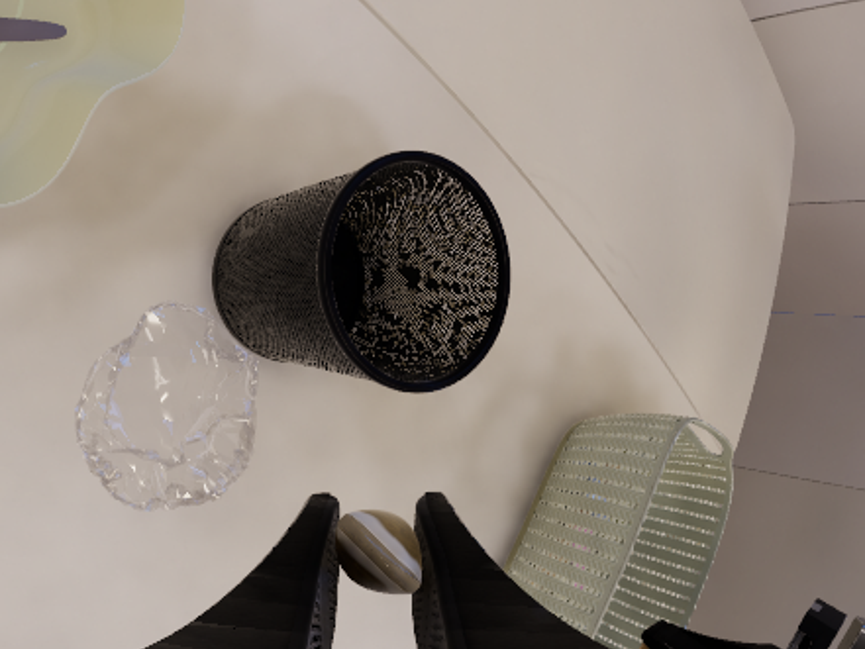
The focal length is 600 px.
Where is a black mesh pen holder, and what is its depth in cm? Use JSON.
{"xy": [277, 302], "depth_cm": 21.2}
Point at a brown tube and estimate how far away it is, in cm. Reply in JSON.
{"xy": [395, 565], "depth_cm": 8.4}
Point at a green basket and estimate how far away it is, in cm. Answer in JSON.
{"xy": [607, 546], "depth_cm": 32.4}
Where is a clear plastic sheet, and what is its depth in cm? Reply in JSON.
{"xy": [173, 375], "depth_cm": 23.7}
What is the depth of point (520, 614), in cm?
7.0
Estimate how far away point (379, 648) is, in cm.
33.5
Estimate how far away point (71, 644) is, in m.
0.235
